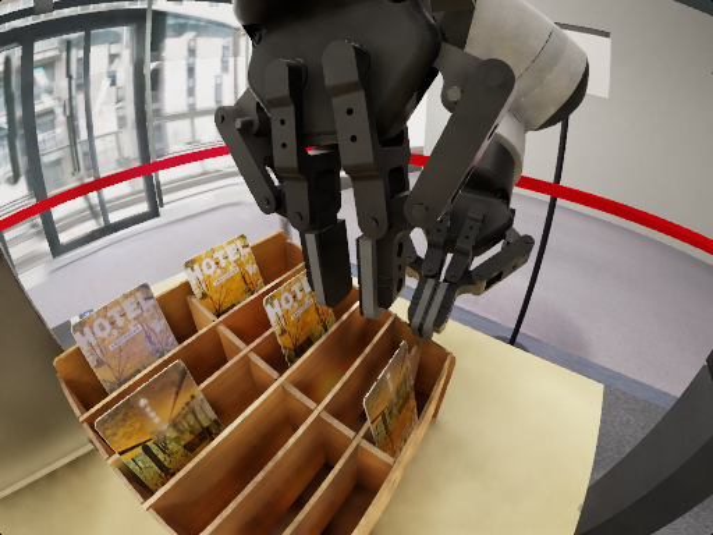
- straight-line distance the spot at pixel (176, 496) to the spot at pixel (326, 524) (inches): 4
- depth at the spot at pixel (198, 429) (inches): 5
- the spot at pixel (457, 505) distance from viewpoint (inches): 7
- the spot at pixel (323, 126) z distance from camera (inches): 4
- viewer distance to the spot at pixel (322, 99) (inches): 4
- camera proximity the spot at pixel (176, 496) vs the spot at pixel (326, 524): spot at pixel (176, 496)
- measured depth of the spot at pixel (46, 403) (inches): 5
